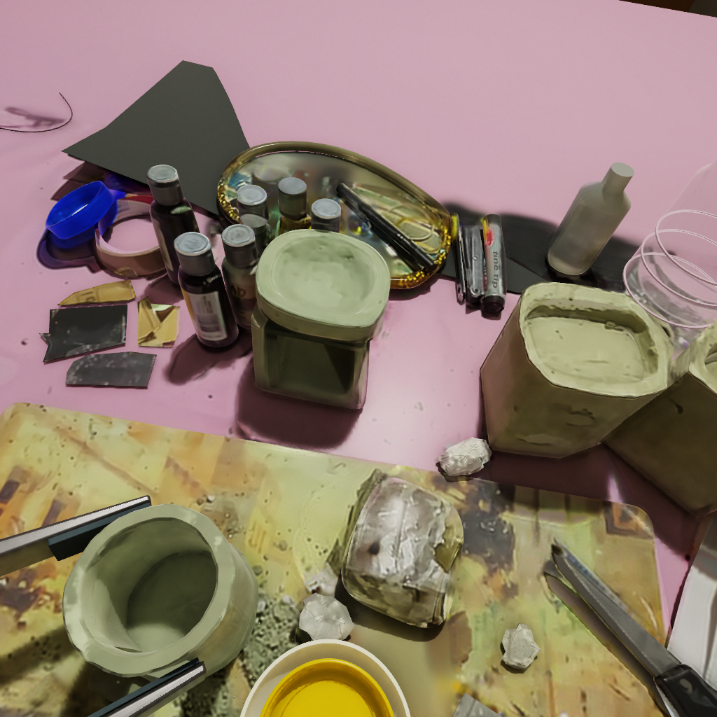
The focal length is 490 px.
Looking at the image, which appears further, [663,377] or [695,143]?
[695,143]

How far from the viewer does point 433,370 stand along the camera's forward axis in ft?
1.23

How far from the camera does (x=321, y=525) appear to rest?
0.30m

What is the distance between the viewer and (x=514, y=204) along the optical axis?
19.55 inches

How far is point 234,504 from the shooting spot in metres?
0.31

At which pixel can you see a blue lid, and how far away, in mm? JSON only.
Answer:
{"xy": [65, 220], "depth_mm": 387}

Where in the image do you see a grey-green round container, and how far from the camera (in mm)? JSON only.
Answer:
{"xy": [168, 602], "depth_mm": 265}

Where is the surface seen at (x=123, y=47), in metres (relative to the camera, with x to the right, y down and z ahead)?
(-0.291, -0.384, 0.604)

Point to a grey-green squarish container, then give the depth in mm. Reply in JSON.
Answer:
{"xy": [319, 353], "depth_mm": 365}

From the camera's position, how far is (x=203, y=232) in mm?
438

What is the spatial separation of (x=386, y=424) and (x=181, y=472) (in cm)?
14.1

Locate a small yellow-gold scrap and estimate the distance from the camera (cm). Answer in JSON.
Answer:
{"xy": [161, 328], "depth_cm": 37.5}

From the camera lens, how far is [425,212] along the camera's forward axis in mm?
464

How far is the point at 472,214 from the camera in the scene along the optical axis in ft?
1.58

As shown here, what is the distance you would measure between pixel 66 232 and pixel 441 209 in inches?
12.68

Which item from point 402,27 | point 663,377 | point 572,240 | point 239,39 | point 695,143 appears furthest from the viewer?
point 402,27

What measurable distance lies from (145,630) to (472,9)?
0.89 meters

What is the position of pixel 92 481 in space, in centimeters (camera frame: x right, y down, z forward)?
(-16.7, 7.7, 30.7)

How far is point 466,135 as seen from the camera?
0.56 metres

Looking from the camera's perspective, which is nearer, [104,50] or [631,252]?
[631,252]

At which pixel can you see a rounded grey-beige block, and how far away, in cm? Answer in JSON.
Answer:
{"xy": [416, 538], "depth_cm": 26.8}

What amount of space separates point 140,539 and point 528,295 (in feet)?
0.84
